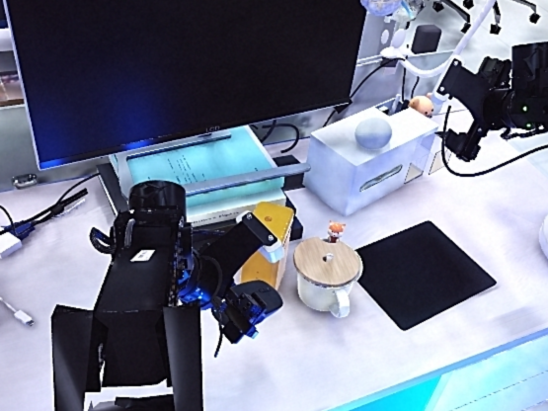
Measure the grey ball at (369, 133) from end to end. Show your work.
Physical span ≈ 6.4 cm
Edge pixels: (354, 133), (391, 133)
Apparent span = 391 - 354 = 37 px
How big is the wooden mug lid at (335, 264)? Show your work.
Physical span ≈ 10.1 cm
Edge pixels: (293, 257), (359, 268)
Apparent span = √((359 - 293)² + (268 - 257)²) = 67 px
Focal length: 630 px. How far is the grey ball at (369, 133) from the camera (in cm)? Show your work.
Distance = focal length · physical span / apparent span = 630 · 6.4 / 37 = 109.0 cm
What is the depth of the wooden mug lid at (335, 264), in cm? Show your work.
Distance = focal length · physical span / apparent span = 630 · 10.1 / 67 = 95.0 cm
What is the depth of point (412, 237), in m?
1.122
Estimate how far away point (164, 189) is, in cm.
66.6
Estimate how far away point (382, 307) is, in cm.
99.4
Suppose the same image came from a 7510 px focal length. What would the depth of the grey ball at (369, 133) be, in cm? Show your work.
Distance = focal length · physical span / apparent span = 7510 · 6.4 / 37 = 1299.0 cm
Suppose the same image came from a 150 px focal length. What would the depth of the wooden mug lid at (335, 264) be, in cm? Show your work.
Distance = focal length · physical span / apparent span = 150 · 10.1 / 67 = 22.6 cm
